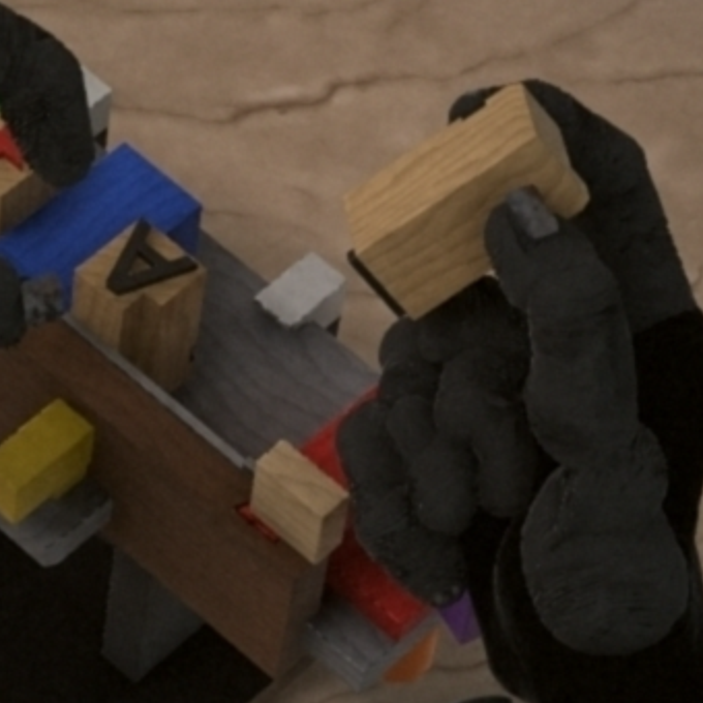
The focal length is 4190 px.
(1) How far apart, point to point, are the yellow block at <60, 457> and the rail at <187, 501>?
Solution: 36 millimeters
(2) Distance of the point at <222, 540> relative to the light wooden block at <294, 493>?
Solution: 37 millimeters
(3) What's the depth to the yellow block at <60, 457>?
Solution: 1102 millimeters
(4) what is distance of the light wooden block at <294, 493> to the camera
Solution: 1066 millimeters
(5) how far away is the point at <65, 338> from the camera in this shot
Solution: 1115 millimeters
